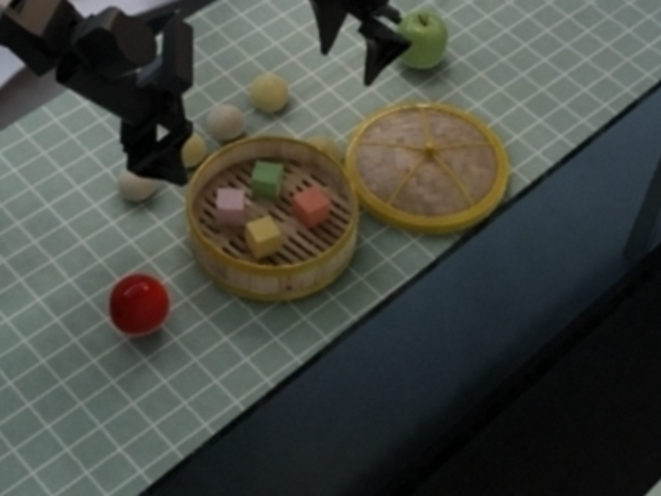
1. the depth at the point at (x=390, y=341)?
2.45 m
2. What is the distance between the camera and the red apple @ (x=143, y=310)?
1.48 m
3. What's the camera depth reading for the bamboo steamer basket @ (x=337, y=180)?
1.66 m
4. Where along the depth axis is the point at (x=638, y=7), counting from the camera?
1.94 m
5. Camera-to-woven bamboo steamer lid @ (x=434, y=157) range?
1.69 m
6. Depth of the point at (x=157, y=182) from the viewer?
1.69 m
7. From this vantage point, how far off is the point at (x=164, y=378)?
1.51 m
